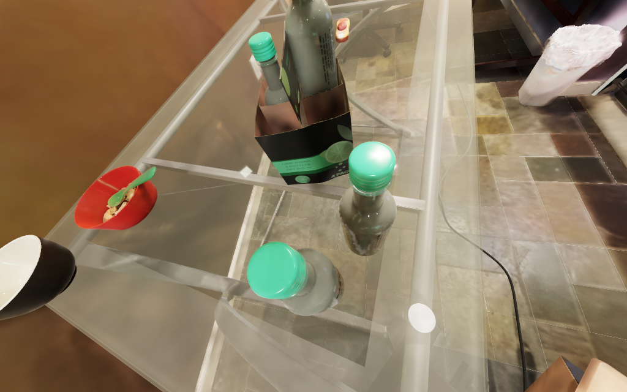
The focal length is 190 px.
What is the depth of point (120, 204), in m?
0.356
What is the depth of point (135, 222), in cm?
33.0
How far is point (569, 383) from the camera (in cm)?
20.8
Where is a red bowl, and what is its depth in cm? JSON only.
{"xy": [130, 215], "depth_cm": 31.4}
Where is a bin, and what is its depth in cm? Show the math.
Position in the image: (544, 86)
Edge pixels: (548, 38), (578, 78)
Apparent size = sqrt((578 - 548)**2 + (78 - 38)**2) = 50 px
Real size ~ 25.0 cm
Distance from the camera = focal length * real size / apparent size = 190 * 25.0 / 50 = 95.0 cm
